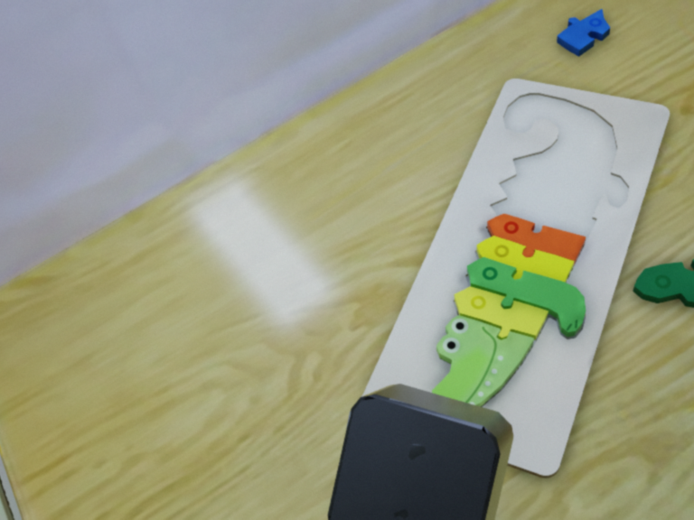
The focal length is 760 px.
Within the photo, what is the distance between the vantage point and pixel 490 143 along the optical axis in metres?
0.57

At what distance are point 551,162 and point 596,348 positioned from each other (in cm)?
15.0

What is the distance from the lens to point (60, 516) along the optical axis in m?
0.49

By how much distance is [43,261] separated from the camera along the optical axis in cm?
60.0

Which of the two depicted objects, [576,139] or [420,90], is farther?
[420,90]

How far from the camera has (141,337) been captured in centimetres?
54.7

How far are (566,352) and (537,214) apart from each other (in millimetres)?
109

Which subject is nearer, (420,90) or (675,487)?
(675,487)

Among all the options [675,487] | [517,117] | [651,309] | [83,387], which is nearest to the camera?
[675,487]

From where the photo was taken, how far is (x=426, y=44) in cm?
64.8

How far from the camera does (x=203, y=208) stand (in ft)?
1.96

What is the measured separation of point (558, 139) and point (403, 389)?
37.7cm

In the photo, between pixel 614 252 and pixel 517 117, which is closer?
pixel 614 252

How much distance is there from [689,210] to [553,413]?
18.1cm

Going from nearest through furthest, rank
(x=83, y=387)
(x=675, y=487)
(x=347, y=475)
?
(x=347, y=475) < (x=675, y=487) < (x=83, y=387)

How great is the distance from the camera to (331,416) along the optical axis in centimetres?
49.0

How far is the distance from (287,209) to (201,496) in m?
0.22

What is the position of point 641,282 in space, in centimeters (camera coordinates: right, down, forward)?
(19.2, 1.4, 49.0)

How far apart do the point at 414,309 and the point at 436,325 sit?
0.065ft

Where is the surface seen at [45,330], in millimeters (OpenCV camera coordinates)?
(-222, 52, 565)

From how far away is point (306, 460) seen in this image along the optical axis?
0.48 meters

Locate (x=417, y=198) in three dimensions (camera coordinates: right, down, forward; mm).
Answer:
(53, -46, 567)

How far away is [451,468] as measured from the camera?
0.22 metres
